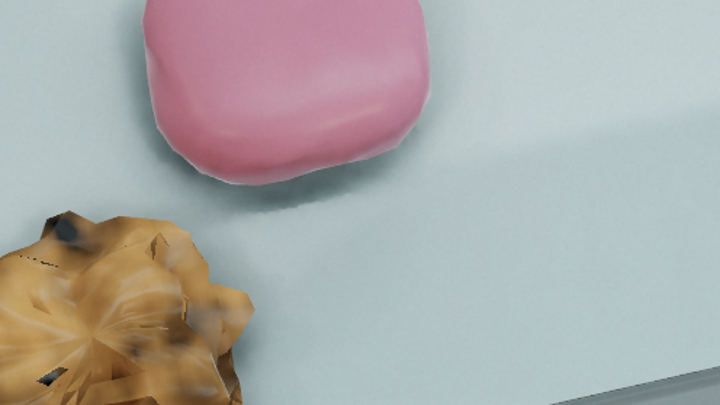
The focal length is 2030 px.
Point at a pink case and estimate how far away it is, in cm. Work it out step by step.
Pixel: (262, 71)
Edge pixels: (149, 88), (423, 16)
Size in the image = √((423 − 149)² + (88 − 16)²) = 283 px
True size ≈ 8.4 cm
Depth = focal length × true size / size in the image = 2030 × 8.4 / 283 = 60.3 cm
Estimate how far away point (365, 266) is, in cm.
60.4
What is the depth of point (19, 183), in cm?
61.4
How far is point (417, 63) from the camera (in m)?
0.60
